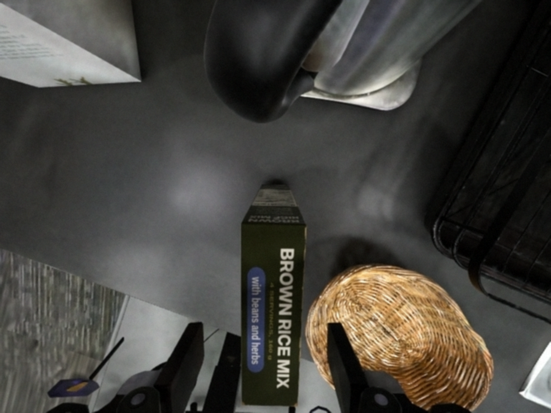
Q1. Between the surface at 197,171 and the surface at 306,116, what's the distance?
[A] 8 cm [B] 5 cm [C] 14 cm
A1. C

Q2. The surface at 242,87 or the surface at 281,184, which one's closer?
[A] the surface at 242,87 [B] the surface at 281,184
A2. A

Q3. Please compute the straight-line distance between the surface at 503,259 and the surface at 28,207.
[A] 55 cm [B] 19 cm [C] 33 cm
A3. A

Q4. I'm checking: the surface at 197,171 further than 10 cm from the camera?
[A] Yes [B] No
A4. A

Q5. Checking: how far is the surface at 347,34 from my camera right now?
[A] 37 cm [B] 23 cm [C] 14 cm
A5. C

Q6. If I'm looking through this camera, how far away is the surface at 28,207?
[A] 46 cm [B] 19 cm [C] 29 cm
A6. C

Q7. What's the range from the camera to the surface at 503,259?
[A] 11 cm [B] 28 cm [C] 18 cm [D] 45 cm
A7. B

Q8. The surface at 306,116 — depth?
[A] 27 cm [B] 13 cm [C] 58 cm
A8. A

